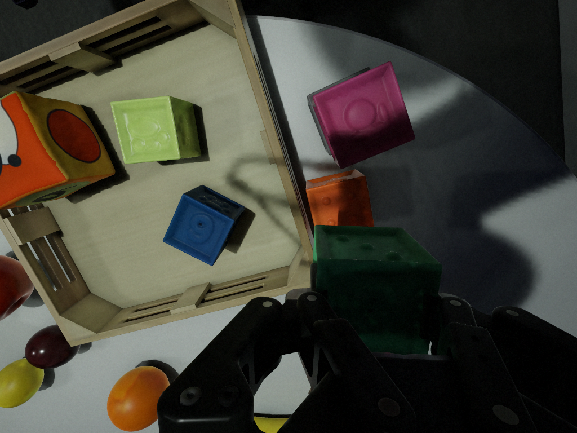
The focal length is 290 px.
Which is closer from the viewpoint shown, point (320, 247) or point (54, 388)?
point (320, 247)

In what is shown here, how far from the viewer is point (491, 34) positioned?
0.891 meters

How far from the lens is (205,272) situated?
345 millimetres

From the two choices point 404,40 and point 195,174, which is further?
point 404,40

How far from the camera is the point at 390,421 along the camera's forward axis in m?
0.062

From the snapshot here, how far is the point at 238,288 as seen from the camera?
1.040 ft

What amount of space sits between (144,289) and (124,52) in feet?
0.864

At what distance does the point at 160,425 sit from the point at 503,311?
121 mm

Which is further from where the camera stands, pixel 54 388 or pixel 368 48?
pixel 54 388

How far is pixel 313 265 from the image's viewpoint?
0.516ft

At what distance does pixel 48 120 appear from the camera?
0.809 ft

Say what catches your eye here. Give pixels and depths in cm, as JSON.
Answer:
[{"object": "blue block", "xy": [203, 228], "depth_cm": 27.5}, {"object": "orange", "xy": [129, 395], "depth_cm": 34.1}, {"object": "pink block", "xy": [349, 128], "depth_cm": 19.9}, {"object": "lime green block", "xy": [169, 123], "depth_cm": 25.2}]

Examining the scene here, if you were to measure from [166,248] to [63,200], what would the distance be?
0.128 meters

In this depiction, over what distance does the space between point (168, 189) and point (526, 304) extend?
43.4 centimetres

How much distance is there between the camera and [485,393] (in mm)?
69

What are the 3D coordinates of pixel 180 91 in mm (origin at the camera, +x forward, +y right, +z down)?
(290, -109, -127)

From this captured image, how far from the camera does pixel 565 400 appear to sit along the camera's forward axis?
9.1cm

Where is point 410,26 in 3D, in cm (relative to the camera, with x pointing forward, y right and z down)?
(89.9, 38.2, -59.4)
